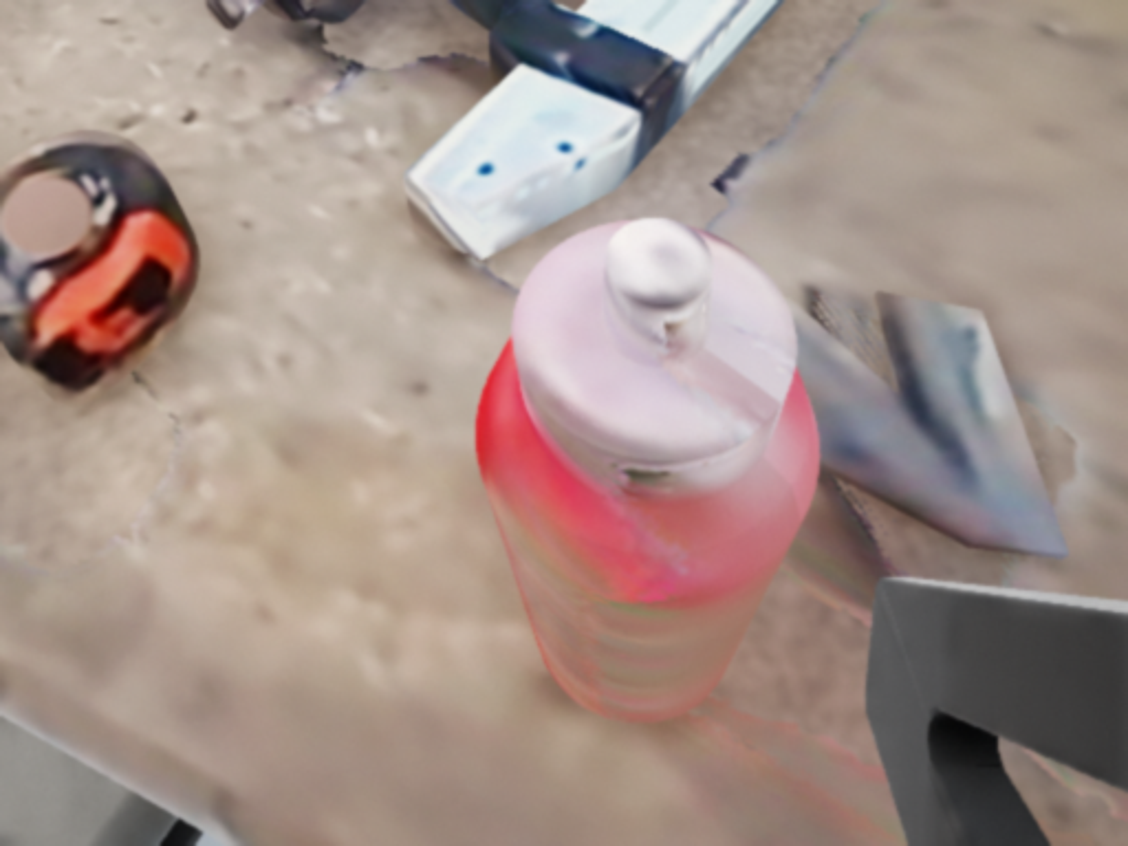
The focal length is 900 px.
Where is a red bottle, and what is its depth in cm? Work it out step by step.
Pixel: (664, 615)
Opposite edges: (491, 504), (817, 430)
Span in the image = sqrt((817 - 491)^2 + (504 - 430)^2) = 334 px
Physical span: about 5.6 cm
Depth = focal length * physical span / span in the image = 900 * 5.6 / 334 = 15.1 cm
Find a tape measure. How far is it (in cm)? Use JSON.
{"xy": [124, 278], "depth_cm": 29.5}
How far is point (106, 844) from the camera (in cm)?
85.0
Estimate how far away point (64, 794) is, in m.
0.866
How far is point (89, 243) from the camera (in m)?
0.299
